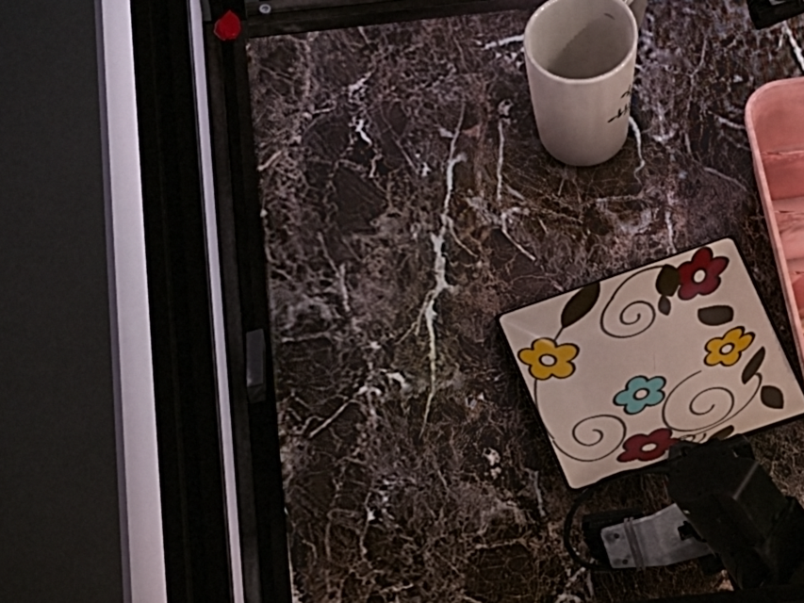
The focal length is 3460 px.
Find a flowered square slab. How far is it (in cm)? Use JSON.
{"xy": [687, 320], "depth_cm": 280.3}
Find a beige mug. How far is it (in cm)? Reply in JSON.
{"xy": [577, 59], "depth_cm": 292.4}
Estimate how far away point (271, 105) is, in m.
2.98
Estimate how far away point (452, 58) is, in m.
3.00
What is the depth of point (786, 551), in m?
2.51
